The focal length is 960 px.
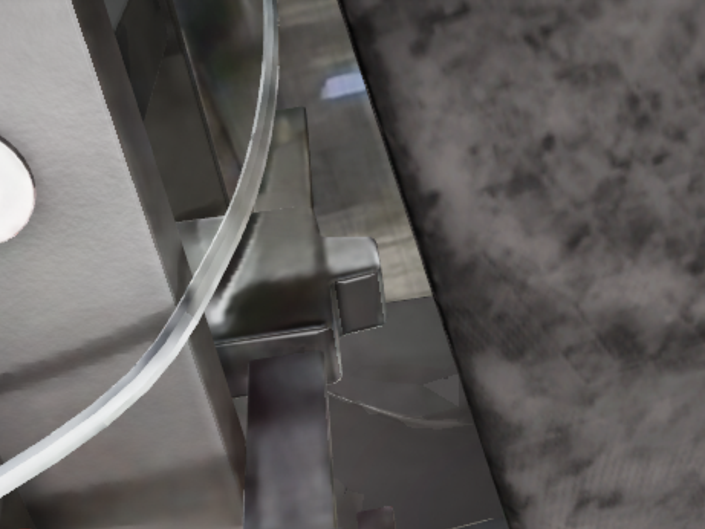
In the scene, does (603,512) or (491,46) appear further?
(603,512)

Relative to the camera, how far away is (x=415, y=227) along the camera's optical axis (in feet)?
0.636

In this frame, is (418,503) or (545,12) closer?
(545,12)

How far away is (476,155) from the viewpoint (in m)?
0.185

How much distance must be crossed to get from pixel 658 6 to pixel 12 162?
0.374 ft

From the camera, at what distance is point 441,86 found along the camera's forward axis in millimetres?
177

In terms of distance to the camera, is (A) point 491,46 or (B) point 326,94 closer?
(A) point 491,46

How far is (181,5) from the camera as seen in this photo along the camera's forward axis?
1038mm

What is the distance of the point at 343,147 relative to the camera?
3.740 ft

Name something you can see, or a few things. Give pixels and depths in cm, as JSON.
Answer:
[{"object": "washer", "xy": [12, 190], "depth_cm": 15.6}]

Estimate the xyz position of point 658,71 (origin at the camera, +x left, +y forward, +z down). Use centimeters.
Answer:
(-5.6, 17.8, -3.5)

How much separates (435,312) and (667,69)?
1.093 metres

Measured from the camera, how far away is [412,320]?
126.6 cm

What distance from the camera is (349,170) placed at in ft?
3.794

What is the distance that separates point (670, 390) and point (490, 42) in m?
0.095

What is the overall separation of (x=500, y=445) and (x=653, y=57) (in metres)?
0.096

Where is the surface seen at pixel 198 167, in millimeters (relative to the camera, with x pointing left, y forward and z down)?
(168, 1044, -106)

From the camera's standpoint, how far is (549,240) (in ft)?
0.645
